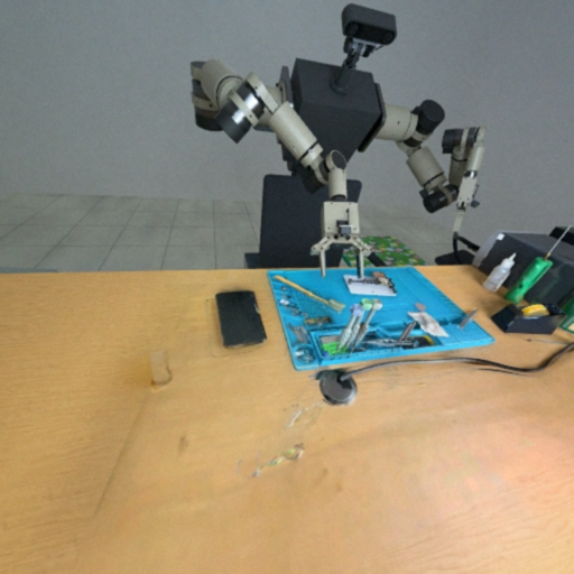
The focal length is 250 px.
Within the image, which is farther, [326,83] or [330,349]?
[326,83]

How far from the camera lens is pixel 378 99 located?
90.2 centimetres

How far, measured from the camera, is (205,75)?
0.679m

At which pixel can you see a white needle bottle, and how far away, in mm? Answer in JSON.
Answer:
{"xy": [497, 278], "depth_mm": 698}

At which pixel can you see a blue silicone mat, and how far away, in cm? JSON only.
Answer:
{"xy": [435, 302], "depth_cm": 64.0}

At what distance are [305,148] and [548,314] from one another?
2.240 ft

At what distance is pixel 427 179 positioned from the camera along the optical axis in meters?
1.056

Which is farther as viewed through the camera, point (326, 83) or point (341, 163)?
point (326, 83)

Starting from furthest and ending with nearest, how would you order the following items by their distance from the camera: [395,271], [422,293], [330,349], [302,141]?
[395,271] → [422,293] → [302,141] → [330,349]

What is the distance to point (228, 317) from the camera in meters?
0.490

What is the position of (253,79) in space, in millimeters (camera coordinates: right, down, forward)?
(-76, -476, 572)

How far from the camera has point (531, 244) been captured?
26.58 inches

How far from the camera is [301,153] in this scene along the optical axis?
638mm

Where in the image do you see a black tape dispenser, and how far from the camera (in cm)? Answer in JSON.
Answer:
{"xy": [546, 323], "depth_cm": 56.9}

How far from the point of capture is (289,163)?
3.770ft

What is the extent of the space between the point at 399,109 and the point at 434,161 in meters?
0.260

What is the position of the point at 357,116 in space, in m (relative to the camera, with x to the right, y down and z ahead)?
(0.239, -0.584, 0.853)

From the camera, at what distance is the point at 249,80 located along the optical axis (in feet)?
1.889

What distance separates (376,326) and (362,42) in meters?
0.774

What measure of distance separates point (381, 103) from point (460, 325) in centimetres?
81.8
